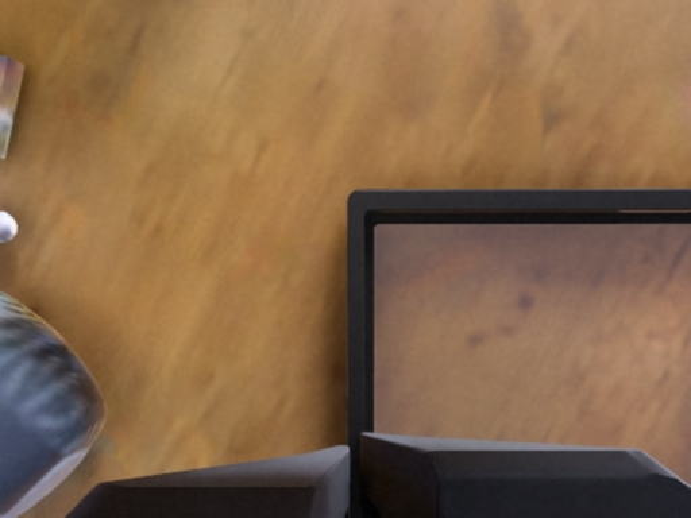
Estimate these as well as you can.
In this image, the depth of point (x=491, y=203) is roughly 10.1 centimetres.
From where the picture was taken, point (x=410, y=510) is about 4.5 centimetres away.
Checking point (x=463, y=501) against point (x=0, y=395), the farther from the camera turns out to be point (x=0, y=395).
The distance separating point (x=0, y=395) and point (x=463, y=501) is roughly 8.4 centimetres.
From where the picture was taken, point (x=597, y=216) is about 10.9 centimetres away.
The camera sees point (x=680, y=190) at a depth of 10.1 centimetres.
